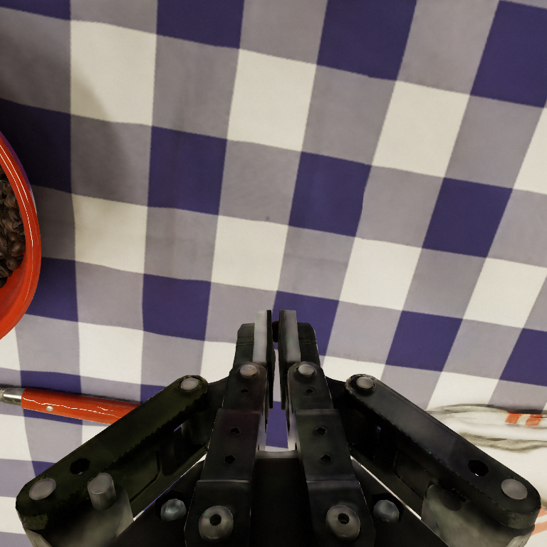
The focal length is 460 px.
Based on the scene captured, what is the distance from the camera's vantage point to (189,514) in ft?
0.315

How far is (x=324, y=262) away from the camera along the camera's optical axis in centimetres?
28.0

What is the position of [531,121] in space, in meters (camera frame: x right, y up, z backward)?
(0.138, 0.081, -0.245)

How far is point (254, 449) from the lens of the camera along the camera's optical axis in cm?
11.4

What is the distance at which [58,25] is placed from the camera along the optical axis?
8.82 inches

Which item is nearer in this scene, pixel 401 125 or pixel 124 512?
pixel 124 512

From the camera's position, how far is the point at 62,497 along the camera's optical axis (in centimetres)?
10.7

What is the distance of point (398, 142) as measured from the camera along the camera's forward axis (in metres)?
0.249

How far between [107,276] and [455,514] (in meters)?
0.232

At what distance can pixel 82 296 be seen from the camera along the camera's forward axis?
11.37 inches

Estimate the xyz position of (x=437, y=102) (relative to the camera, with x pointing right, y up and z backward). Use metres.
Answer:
(0.086, 0.090, -0.241)

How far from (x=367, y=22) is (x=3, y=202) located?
20.9 cm

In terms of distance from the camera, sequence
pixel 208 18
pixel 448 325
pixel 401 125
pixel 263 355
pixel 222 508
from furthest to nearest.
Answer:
pixel 448 325, pixel 401 125, pixel 208 18, pixel 263 355, pixel 222 508

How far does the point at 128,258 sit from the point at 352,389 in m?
0.182

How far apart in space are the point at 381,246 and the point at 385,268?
1.5cm

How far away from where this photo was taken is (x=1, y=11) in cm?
22.1

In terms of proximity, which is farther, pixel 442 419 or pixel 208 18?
pixel 442 419
